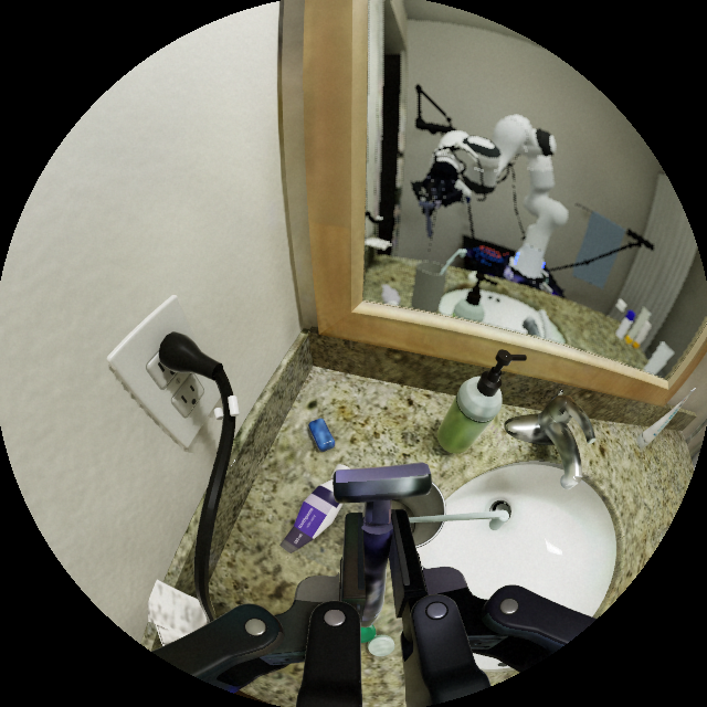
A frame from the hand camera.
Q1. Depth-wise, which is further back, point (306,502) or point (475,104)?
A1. point (306,502)

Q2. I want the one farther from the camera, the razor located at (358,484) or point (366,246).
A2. point (366,246)

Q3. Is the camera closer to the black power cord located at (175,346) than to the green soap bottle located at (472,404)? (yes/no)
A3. yes

